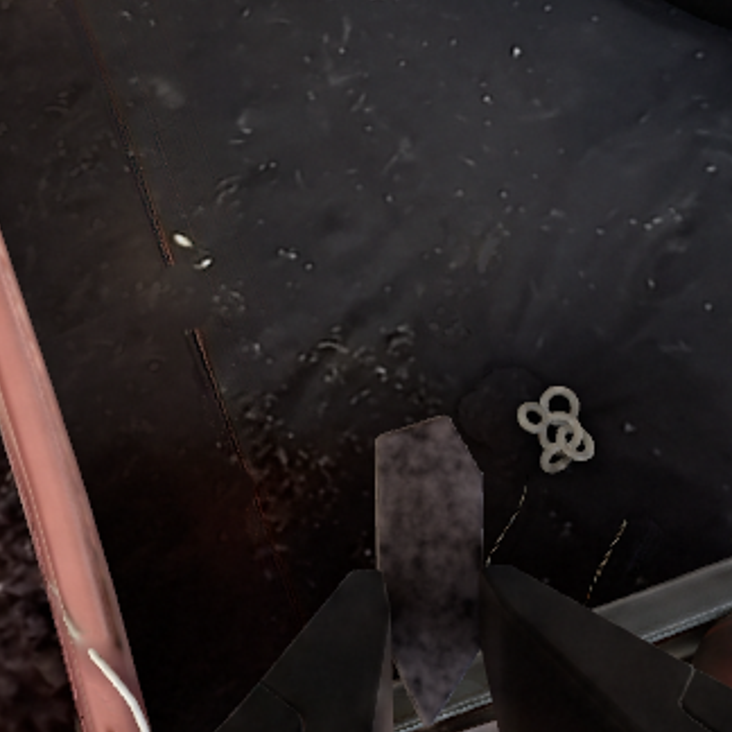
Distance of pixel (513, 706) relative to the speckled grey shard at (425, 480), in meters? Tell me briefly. Between the speckled grey shard at (425, 480) and pixel (513, 706), the distance is 0.03m.
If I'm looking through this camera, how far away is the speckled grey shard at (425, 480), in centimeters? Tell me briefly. The distance between the lens and the speckled grey shard at (425, 480) is 11cm.
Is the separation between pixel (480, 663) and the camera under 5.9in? no
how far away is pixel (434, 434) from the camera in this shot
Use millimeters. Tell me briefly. Pixel (434, 434) is at a depth of 111mm.
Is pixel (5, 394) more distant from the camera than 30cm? no
